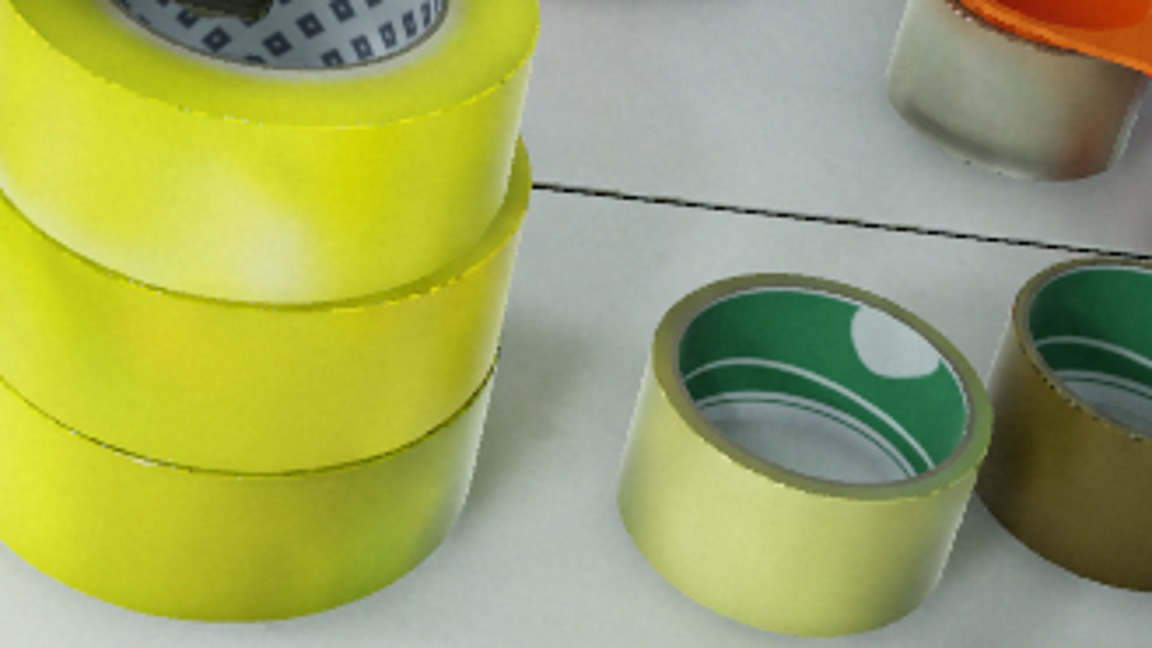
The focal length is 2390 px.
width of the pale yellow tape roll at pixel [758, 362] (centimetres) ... 8.7
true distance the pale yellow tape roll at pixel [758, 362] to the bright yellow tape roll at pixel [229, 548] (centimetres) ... 16.8
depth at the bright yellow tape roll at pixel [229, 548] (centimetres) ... 55.2
